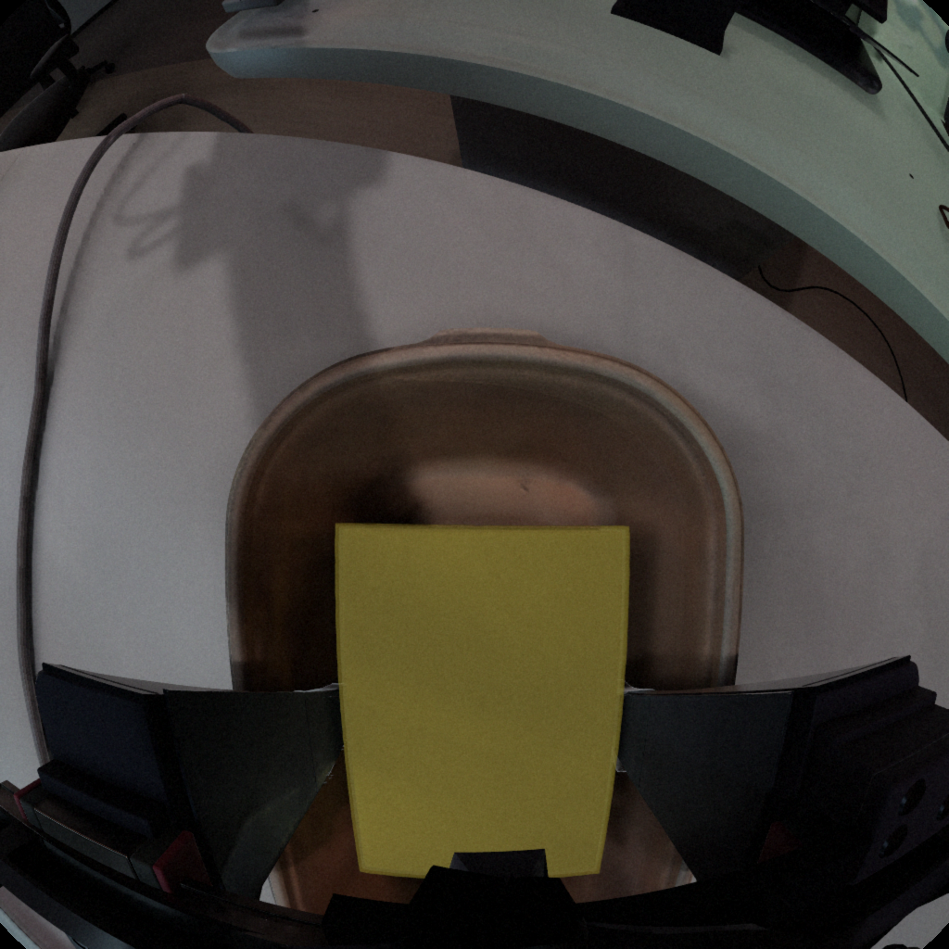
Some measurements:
The gap from the gripper tips to the point at column 892, row 577 is around 180 mm.
Centering the tool tip on the point at column 398, row 156 calls for a sideways translation of 33 mm left.
Looking through the camera, the point at column 398, row 156 is about 155 mm away.
